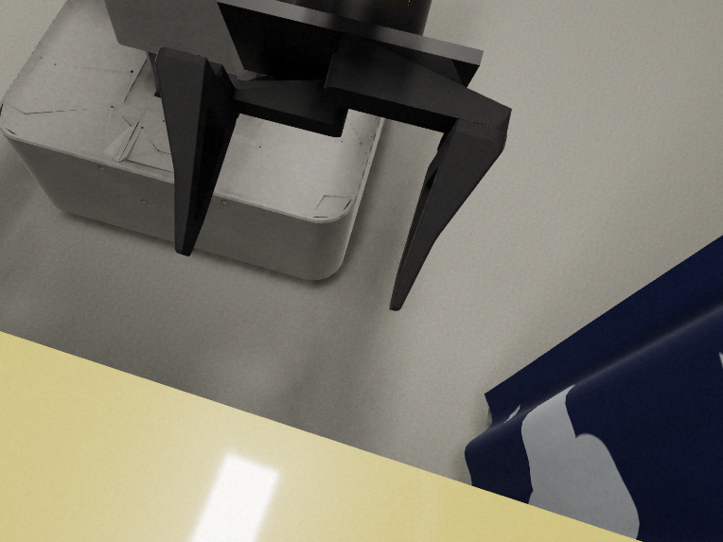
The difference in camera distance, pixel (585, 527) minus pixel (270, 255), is -719 millimetres.
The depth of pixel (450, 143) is 222 millimetres.
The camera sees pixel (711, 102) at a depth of 1240 millimetres.
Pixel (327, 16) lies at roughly 221 millimetres from the camera.
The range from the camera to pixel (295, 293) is 958 millimetres.
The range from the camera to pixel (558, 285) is 1025 millimetres.
